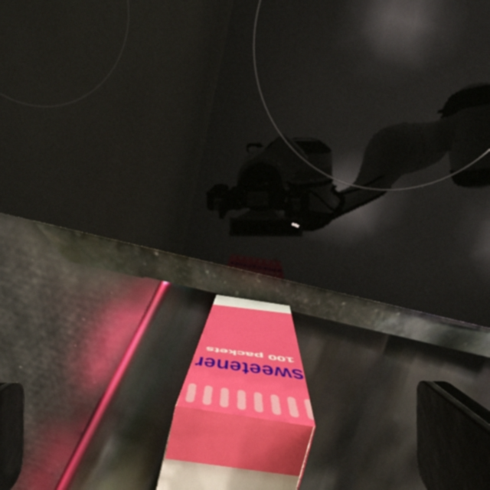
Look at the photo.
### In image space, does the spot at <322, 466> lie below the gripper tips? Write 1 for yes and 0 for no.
1

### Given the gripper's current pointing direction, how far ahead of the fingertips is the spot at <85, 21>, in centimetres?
17.0 cm

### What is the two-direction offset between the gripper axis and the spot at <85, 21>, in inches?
4.3 in to the left, then 7.9 in up

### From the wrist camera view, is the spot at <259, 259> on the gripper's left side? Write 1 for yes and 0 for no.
0

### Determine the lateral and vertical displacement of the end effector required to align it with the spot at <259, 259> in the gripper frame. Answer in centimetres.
1.7 cm to the right, then 2.8 cm up

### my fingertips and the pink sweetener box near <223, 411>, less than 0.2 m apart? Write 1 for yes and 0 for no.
1

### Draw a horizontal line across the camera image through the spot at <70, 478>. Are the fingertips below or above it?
above

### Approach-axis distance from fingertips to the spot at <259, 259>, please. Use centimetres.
19.9 cm

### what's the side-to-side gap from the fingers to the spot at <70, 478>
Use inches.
6.3 in to the left

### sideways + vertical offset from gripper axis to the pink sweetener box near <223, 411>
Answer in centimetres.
0.4 cm to the left, then 3.1 cm down

